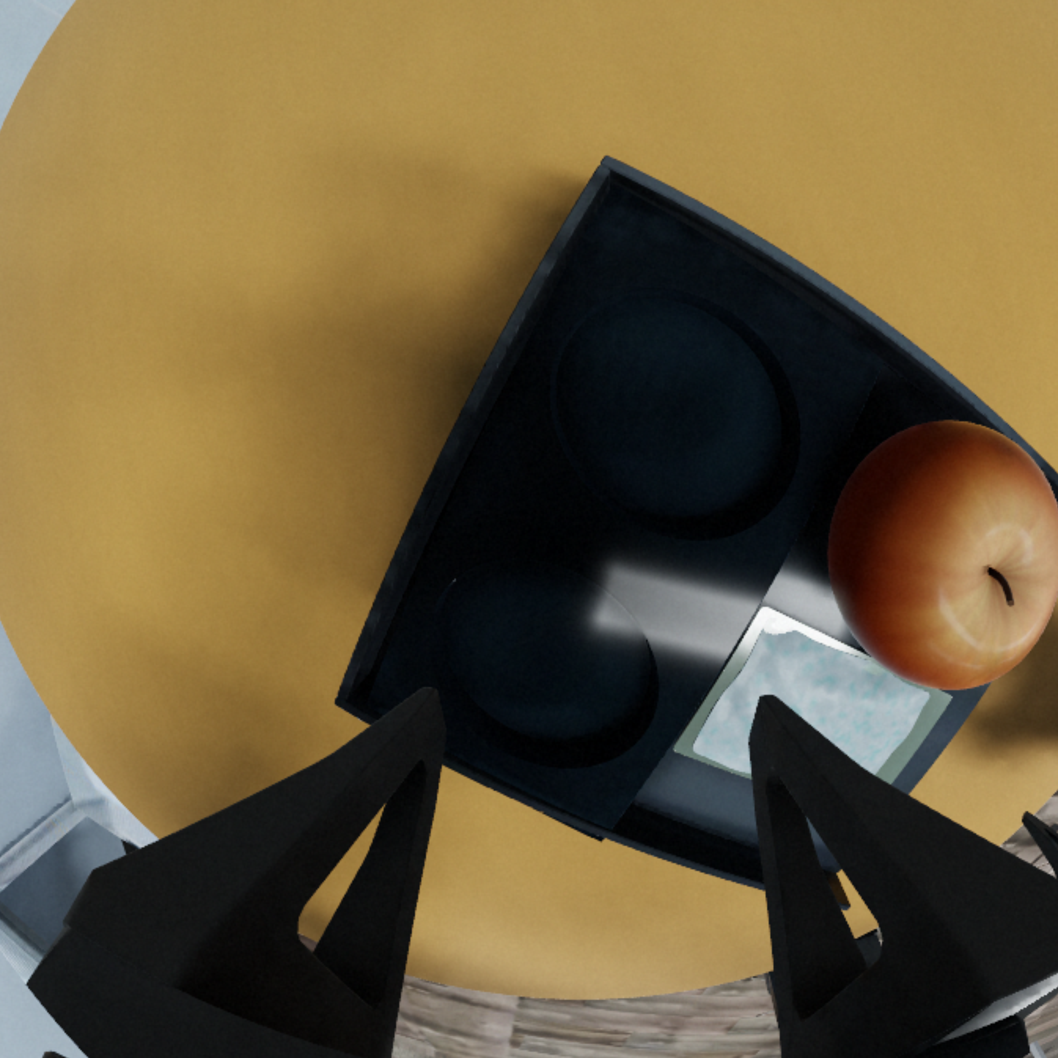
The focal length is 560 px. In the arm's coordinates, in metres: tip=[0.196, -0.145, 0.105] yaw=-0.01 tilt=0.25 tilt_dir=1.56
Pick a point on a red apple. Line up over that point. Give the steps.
Red apple: at (981, 584)
Going straight down, the gripper lands at: (601, 589)
Gap right in the picture ~ 0.101 m
Gap up in the picture ~ 0.020 m
Picture right, in the arm's axes = (cos(yaw), sin(yaw)) = (cos(-0.01), sin(-0.01)) = (1.000, -0.010)
Picture up, in the arm's axes = (-sin(yaw), cos(yaw)) = (0.010, 1.000)
Move = gap right * picture right + gap up * picture up = 0.101 * (1.000, -0.010) + 0.020 * (0.010, 1.000) = (0.101, 0.019) m
Goal = tip + move = (0.196, -0.145) + (0.101, 0.019) = (0.297, -0.126) m
Distance to move = sqrt(0.101**2 + 0.019**2) = 0.103 m
Lined up before the move (within 0.02 m)? 0.103 >= 0.02, so no
